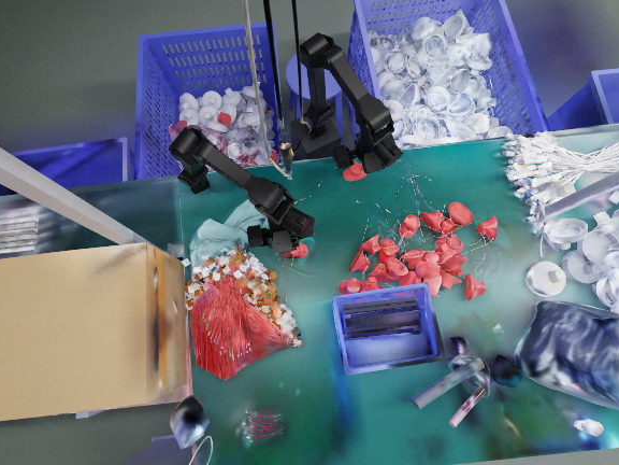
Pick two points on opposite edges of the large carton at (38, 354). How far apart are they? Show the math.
Real size ≈ 39.3 cm
Edges: (26, 255), (46, 415)
Size in pixels = sqrt((46 - 26)^2 + (415 - 255)^2) = 161 px
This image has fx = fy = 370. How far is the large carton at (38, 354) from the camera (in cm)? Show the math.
Depth = focal length * real size / size in pixels = 370 * 39.3 / 161 = 90.3 cm
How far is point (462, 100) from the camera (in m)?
1.717
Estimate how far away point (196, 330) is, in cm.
114.8
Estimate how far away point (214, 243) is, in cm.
119.4
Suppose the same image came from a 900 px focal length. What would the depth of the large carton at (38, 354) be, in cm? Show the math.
Depth = focal length * real size / size in pixels = 900 * 39.3 / 161 = 219.7 cm
